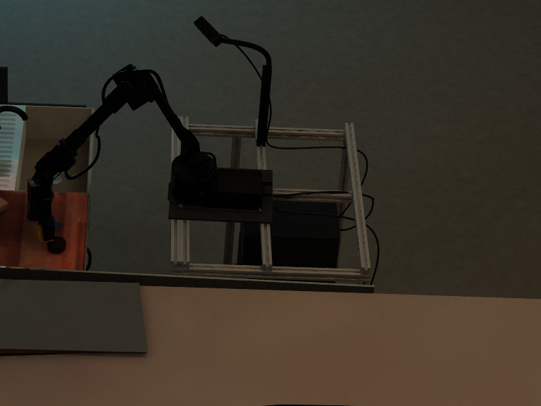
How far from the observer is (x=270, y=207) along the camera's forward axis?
14.929 feet

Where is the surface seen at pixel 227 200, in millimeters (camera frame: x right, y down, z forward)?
(-93, -5, 4524)

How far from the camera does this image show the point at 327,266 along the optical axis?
4825mm

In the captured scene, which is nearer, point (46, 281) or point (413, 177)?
point (46, 281)

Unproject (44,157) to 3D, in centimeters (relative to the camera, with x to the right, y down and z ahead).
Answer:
(-47.5, -9.5, 436.2)

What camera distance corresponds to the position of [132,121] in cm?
584.4

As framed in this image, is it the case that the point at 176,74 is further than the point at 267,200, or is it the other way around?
the point at 176,74

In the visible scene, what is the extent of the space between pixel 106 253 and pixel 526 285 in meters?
1.088

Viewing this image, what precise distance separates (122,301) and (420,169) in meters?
1.834

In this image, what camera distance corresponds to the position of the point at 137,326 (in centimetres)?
403.0

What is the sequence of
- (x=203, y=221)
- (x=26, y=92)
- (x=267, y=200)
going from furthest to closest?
(x=26, y=92)
(x=203, y=221)
(x=267, y=200)

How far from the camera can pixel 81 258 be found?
447.3 cm

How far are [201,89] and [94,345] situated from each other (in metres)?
2.113

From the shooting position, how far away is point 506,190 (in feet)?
18.722

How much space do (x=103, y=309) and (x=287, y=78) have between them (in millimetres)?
2124

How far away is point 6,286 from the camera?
409.9 cm

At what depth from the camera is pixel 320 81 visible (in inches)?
239.22
